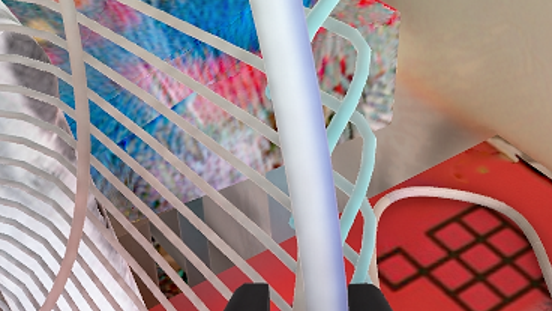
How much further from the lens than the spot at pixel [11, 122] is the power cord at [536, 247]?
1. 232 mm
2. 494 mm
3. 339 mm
3
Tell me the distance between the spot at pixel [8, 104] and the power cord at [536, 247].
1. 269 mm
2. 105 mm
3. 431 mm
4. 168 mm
3
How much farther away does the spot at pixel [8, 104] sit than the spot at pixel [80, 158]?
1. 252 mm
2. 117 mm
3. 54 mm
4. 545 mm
2
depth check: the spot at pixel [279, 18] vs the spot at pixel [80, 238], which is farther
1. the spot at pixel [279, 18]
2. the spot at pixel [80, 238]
2
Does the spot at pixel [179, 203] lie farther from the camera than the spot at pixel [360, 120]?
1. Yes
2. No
1
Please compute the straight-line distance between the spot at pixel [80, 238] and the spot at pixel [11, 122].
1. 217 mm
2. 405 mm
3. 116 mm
3
